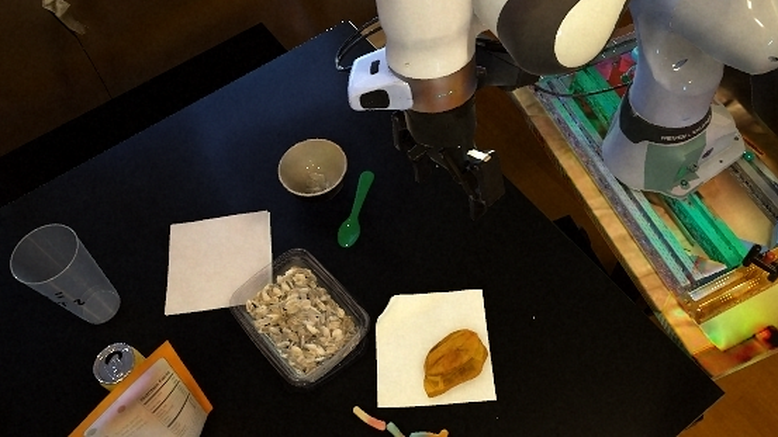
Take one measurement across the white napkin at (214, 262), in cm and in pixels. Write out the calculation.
True size ≈ 16.7 cm
Edges: (168, 269), (271, 255)
Size in the image = √((271 - 168)² + (269 - 255)²) = 104 px
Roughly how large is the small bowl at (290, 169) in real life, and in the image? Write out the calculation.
True size ≈ 11.1 cm
Edges: (278, 171), (345, 171)
Size in the image = 345 - 278 = 67 px
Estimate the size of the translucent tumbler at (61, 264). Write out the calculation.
True size ≈ 17.9 cm
Edges: (21, 239), (120, 301)
Size in the image = √((120 - 21)² + (301 - 239)²) = 117 px
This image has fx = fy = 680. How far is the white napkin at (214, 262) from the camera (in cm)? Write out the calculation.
Distance from the camera = focal length × true size / size in the image = 680 × 16.7 / 104 = 109.2 cm
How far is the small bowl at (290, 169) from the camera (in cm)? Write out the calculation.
Distance from the camera = focal length × true size / size in the image = 680 × 11.1 / 67 = 112.7 cm
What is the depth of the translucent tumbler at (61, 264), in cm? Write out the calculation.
Distance from the camera = focal length × true size / size in the image = 680 × 17.9 / 117 = 104.0 cm
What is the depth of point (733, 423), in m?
1.582
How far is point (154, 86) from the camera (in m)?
1.742
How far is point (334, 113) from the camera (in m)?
1.255
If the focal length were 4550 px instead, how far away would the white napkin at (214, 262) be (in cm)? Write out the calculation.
Distance from the camera = focal length × true size / size in the image = 4550 × 16.7 / 104 = 730.6 cm
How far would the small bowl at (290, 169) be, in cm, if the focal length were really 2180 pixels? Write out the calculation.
Distance from the camera = focal length × true size / size in the image = 2180 × 11.1 / 67 = 361.2 cm
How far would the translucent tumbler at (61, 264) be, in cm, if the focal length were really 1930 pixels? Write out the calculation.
Distance from the camera = focal length × true size / size in the image = 1930 × 17.9 / 117 = 295.3 cm
